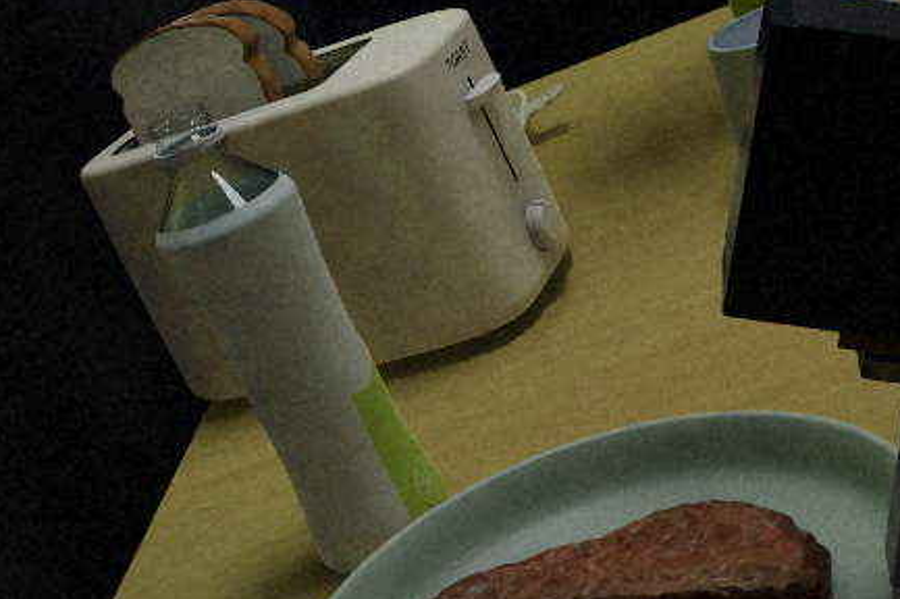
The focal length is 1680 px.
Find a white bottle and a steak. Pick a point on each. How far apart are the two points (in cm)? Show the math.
White bottle: pixel (256, 231), depth ≈ 68.4 cm
Steak: pixel (720, 554), depth ≈ 55.2 cm
Gap in the image plane ≈ 21.3 cm
Depth gap = 68.4 - 55.2 = 13.2 cm
Distance = √(gap in the image plane² + depth gap²) = √(21.3² + 13.2²) = 25.1 cm
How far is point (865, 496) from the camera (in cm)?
56.6
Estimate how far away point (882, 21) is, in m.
0.442
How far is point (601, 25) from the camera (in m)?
1.893
